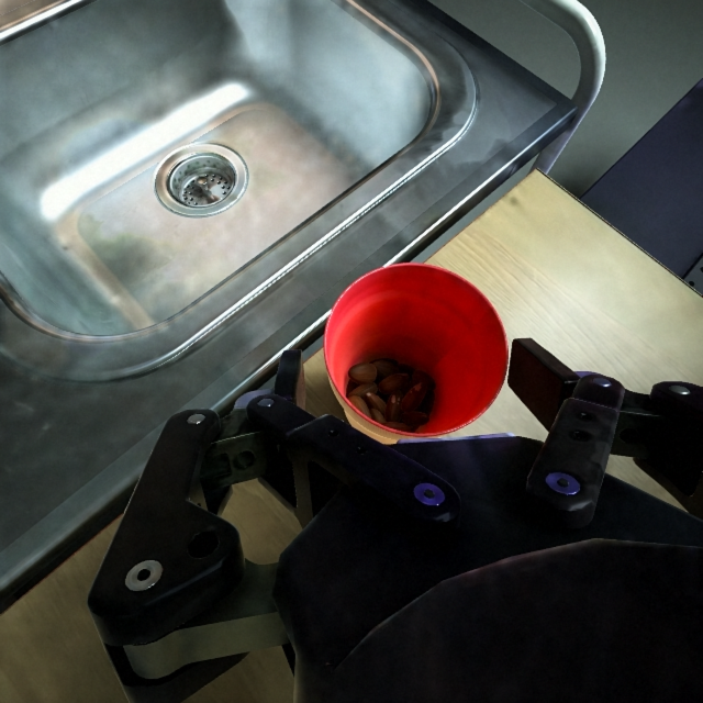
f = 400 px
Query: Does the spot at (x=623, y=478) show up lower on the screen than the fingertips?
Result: yes
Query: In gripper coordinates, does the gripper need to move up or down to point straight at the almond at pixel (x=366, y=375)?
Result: down
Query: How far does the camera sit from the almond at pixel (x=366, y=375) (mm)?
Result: about 237 mm
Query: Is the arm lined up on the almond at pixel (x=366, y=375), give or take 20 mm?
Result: no
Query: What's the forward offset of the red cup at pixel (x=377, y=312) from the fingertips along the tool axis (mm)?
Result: about 35 mm
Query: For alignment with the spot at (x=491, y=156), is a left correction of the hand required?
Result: no
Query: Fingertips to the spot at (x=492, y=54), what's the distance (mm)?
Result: about 369 mm
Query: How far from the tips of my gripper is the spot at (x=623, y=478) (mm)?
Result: about 182 mm
